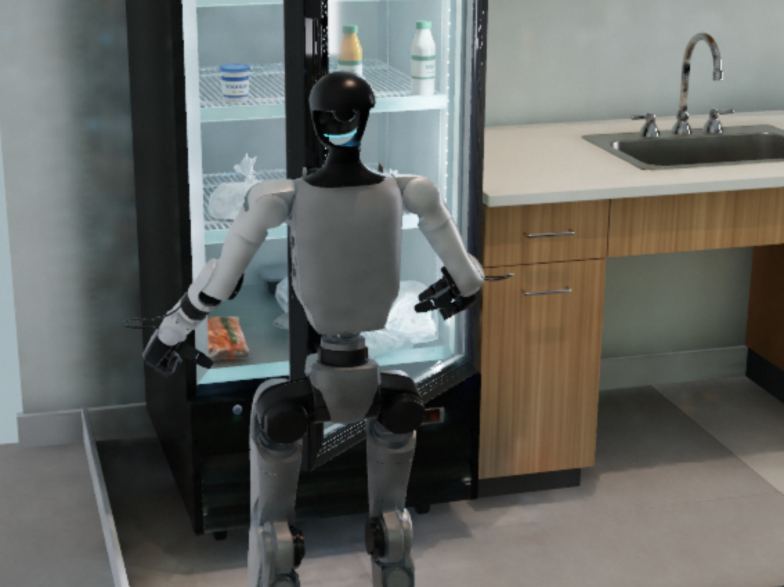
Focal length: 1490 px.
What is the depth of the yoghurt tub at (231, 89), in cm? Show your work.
Physical size: about 9.0 cm
Edge pixels: (235, 63), (235, 101)
Apparent size = 101 - 63 = 38 px
Depth = focal length * physical size / apparent size = 1490 * 9.0 / 38 = 352.9 cm
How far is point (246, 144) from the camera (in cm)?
407.9
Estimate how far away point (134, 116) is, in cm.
396.8
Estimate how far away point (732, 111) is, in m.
4.304
